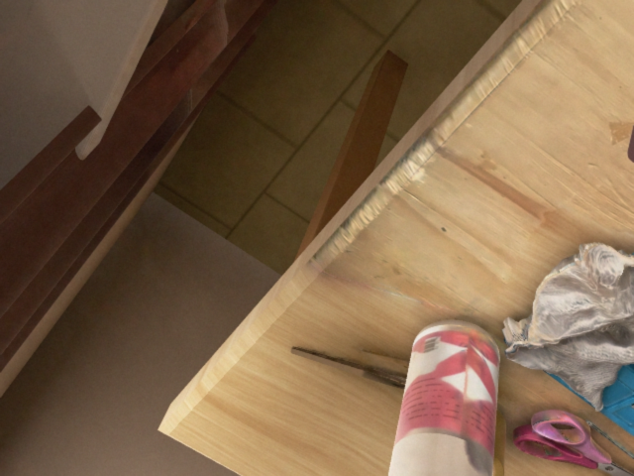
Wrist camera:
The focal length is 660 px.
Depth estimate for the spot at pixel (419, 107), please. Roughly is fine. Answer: Depth: 1.28 m.
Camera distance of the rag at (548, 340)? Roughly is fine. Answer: It's about 0.39 m away.
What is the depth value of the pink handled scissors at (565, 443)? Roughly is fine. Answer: 0.48 m or so.
